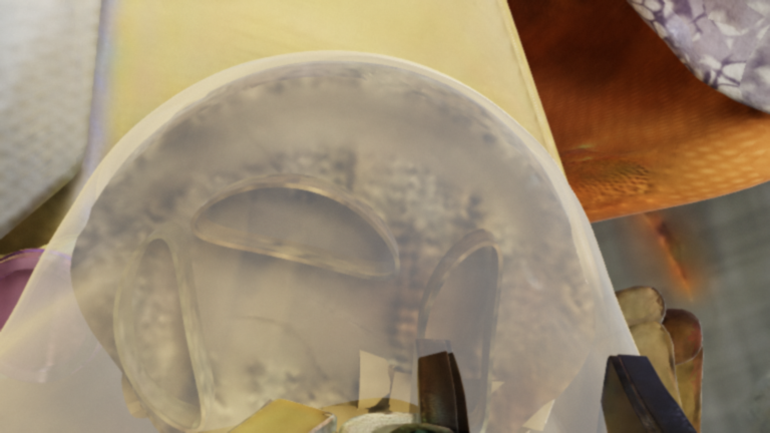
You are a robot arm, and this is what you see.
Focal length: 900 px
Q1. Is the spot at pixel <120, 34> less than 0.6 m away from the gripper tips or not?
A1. yes

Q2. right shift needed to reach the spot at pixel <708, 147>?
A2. yes

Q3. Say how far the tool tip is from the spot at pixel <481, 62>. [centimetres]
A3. The spot at pixel <481, 62> is 21.0 cm away.

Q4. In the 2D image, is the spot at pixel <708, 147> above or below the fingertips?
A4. In the 2D image, the spot at pixel <708, 147> is above the fingertips.

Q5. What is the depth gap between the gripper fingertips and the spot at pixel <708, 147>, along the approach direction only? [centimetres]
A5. Estimated 22.9 cm.

